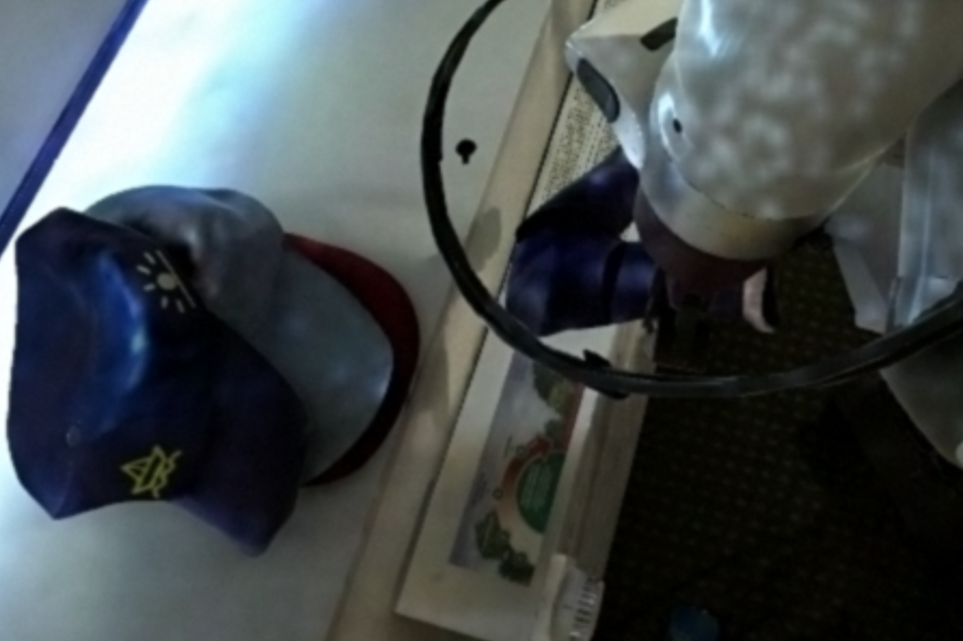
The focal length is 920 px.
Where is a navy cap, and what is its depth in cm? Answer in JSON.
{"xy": [223, 452], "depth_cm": 61.6}
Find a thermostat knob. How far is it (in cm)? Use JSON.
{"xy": [564, 631], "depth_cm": 80.5}
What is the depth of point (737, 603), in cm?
134.2
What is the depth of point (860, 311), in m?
0.394
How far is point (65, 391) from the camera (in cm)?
59.8
